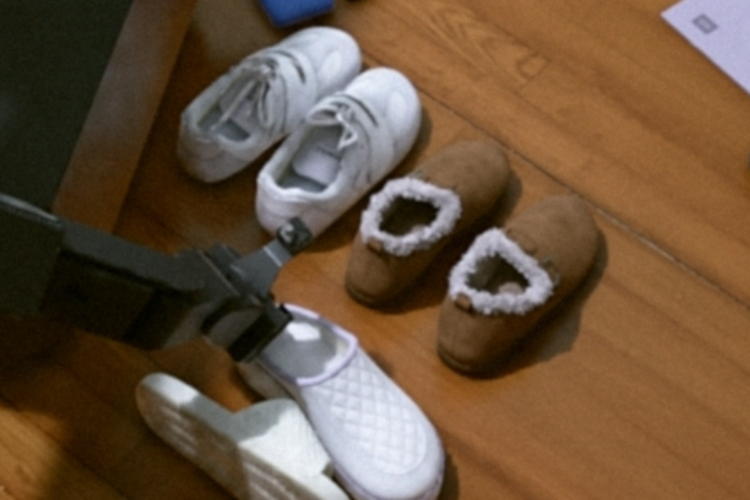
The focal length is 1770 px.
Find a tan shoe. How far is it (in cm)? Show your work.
Position in the image: (442, 215)
Edge pixels: (388, 182), (447, 246)
Apparent span = √((447 - 388)² + (246 - 182)²) = 87 px
Physical span ≈ 9.1 cm
Depth = focal length · physical span / apparent span = 1770 · 9.1 / 87 = 185.1 cm
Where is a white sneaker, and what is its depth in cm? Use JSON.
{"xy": [313, 58], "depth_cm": 193.8}
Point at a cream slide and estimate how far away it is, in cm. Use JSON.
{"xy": [264, 467], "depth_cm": 165.1}
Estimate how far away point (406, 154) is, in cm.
195.7
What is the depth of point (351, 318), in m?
1.855
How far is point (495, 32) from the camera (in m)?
2.060
